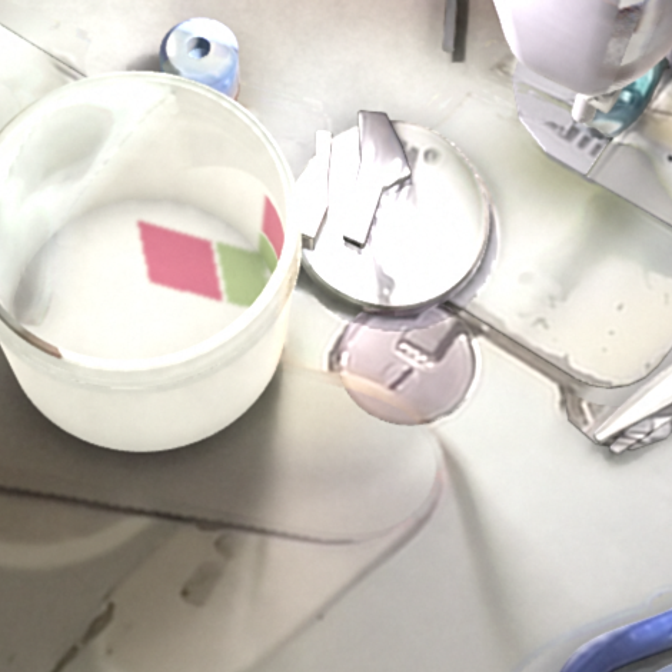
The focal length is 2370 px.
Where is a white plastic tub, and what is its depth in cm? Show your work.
Pixel: (179, 205)
Edge pixels: (131, 71), (131, 451)
Size in the image = 451 − 71 = 380 px
True size ≈ 11.2 cm
Depth = focal length × true size ÷ size in the image = 2370 × 11.2 ÷ 380 = 69.9 cm
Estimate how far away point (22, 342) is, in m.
0.668
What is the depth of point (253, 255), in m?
0.746
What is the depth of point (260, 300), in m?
0.666
